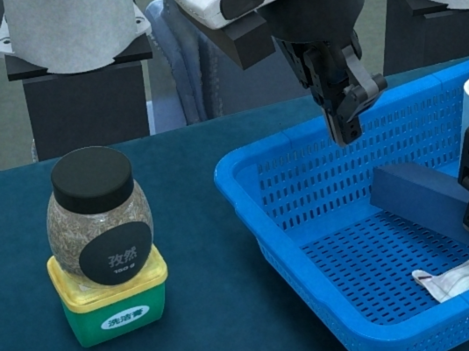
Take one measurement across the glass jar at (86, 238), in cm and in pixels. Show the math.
Actual span: about 8.3 cm
Endpoints: (50, 244), (153, 228)
Span in the image = sqrt((153 - 50)^2 + (244 - 228)^2) = 104 px
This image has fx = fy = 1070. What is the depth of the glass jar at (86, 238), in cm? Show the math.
Distance = focal length * actual span / span in the image = 1070 * 8.3 / 104 = 85.4 cm
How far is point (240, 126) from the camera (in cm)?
116.9
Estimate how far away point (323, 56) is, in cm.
74.5
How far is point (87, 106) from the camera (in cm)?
128.6
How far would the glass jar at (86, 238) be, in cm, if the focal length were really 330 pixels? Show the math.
Distance = focal length * actual span / span in the image = 330 * 8.3 / 104 = 26.3 cm
